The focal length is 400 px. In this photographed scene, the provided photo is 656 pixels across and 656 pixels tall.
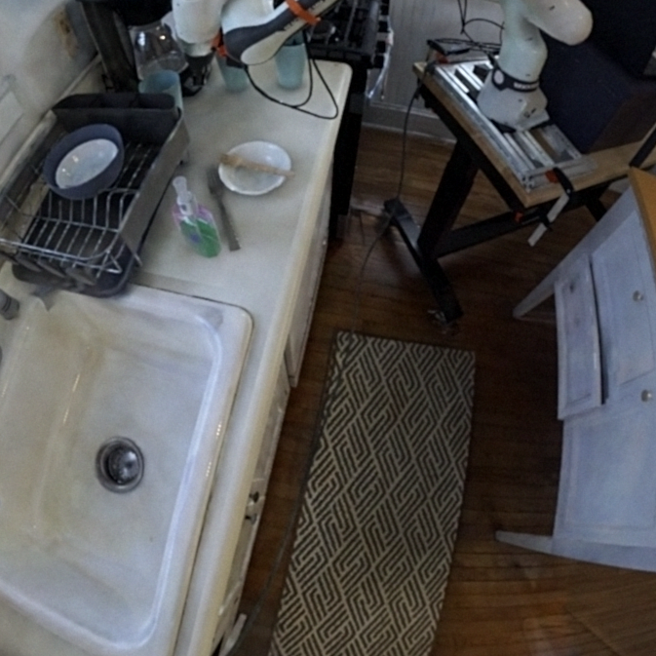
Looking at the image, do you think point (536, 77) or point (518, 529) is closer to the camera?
point (536, 77)

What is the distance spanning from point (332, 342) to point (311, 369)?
13.8 cm

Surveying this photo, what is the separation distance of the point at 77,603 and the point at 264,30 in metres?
0.985

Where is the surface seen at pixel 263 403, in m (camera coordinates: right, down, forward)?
(-0.094, 0.113, 0.588)

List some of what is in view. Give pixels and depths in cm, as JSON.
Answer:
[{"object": "black coffee maker", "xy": [114, 2], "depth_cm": 53.8}, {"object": "grey dish rack", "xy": [106, 235], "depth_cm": 64.6}]

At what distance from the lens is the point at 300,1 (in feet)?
1.524

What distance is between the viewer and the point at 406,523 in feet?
4.392

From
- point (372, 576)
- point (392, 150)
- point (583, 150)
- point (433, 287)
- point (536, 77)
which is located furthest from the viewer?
point (392, 150)

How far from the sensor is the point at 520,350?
1598 mm

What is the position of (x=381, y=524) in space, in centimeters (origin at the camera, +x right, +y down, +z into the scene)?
(19.8, 71.3, 133.5)

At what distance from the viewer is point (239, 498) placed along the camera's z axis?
0.536 metres

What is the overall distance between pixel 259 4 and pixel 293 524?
1488mm

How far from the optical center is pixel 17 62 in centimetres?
51.0

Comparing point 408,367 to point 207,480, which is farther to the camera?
point 408,367

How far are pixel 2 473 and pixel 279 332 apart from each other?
0.593 m

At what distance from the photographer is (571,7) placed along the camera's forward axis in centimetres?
50.9

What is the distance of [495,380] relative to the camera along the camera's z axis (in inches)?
60.95

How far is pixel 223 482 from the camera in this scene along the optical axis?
0.537m
